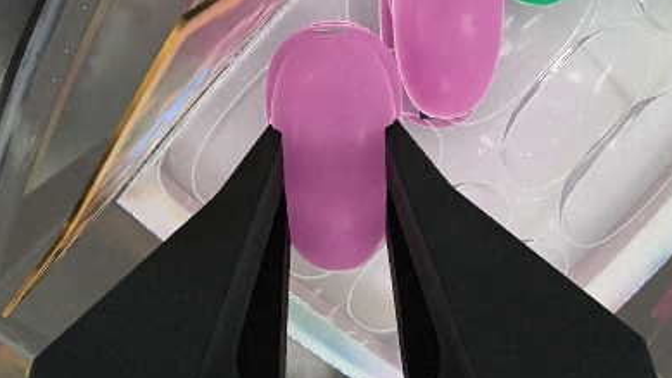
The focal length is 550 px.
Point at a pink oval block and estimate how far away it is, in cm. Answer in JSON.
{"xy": [315, 114], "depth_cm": 10.5}
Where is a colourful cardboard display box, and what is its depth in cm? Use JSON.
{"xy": [196, 37], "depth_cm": 5.3}
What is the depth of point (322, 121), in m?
0.105
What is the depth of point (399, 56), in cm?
12.8
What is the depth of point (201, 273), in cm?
6.3
